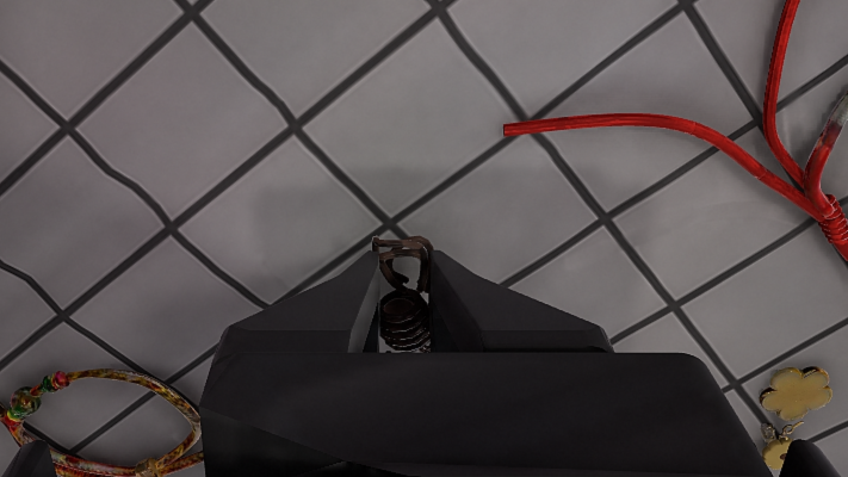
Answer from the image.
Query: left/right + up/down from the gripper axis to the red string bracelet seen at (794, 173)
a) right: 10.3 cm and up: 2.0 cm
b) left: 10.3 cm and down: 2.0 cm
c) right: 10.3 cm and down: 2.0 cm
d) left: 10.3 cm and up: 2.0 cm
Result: a
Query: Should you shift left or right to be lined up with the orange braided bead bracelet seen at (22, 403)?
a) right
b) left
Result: b
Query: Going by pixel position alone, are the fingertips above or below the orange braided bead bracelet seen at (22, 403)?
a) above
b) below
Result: a
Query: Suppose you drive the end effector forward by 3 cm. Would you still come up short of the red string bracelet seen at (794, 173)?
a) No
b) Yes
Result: a
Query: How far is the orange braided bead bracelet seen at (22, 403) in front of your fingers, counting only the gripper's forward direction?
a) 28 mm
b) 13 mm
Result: b
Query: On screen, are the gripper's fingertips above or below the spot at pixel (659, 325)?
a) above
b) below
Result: a
